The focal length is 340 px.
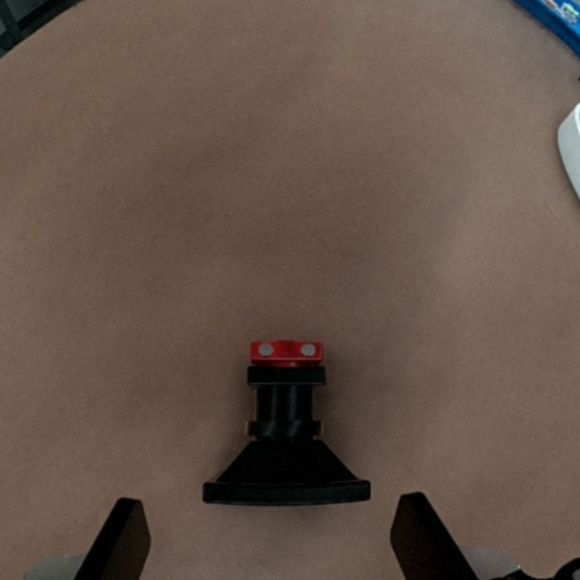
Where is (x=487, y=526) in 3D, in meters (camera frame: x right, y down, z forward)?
(0.101, 0.118, 0.121)

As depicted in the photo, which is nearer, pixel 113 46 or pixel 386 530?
pixel 386 530

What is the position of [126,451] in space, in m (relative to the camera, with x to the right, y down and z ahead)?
(-0.069, 0.071, 0.122)

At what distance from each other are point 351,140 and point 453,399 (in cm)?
14.7

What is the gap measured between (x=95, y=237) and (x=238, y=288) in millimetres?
80

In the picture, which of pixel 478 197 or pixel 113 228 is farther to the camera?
pixel 478 197

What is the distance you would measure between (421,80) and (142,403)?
27.1cm

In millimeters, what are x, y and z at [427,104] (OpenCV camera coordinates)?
(98, -126, 197)

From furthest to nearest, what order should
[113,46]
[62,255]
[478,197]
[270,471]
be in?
[113,46], [478,197], [62,255], [270,471]

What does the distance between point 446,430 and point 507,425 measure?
0.038 meters

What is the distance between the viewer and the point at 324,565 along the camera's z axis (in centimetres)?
11.3

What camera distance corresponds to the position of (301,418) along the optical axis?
0.109 m

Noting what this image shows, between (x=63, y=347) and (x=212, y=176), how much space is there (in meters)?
0.114

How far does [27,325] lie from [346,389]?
156mm

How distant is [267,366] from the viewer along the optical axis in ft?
0.376

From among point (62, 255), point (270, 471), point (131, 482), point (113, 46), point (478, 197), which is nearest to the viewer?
point (270, 471)

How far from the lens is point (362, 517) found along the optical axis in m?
0.121

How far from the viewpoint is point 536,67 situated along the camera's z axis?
0.246 metres

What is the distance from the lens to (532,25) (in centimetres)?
29.7

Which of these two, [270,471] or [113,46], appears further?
[113,46]

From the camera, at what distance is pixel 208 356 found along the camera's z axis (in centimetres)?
13.8

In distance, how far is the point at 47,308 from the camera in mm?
136

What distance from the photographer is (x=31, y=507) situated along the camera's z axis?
0.345 feet
